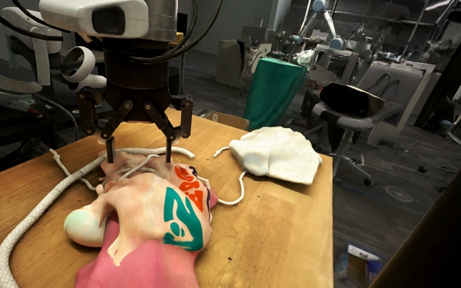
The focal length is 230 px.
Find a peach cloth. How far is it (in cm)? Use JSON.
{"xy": [151, 199], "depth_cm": 30.9}
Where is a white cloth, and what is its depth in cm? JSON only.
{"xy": [277, 144], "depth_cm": 55.9}
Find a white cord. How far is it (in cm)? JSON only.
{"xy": [130, 171], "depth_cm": 39.6}
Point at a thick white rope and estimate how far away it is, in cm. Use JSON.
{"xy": [18, 233], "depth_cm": 31.9}
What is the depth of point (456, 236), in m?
0.075
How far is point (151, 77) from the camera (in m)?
0.272
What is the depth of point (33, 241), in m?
0.322
